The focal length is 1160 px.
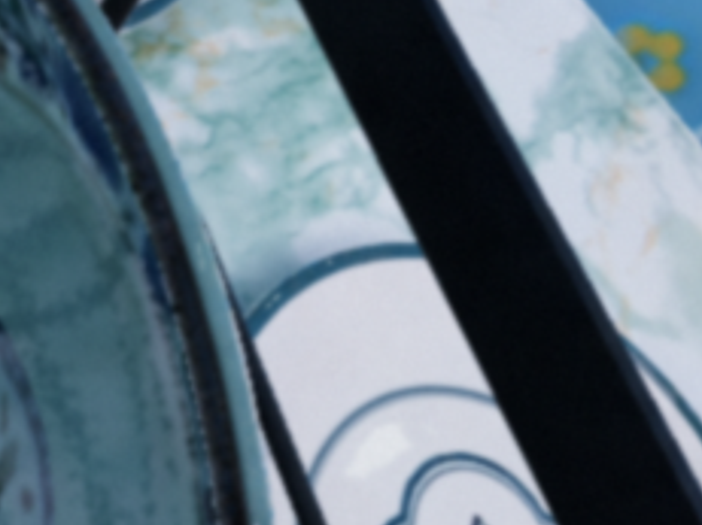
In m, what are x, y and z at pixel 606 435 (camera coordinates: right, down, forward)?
(0.022, 0.016, 0.108)

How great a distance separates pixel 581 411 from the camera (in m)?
0.110

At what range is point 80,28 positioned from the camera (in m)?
0.091

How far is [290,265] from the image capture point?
31.5cm

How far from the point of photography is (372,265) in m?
0.304

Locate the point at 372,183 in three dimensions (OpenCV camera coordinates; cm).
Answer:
(0.5, -2.3, 35.0)

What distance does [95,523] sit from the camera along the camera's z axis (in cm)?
12.1

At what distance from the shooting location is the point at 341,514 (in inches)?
10.80

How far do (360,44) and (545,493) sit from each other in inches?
1.96

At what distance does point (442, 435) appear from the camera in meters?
0.306

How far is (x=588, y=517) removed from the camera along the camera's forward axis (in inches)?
4.33
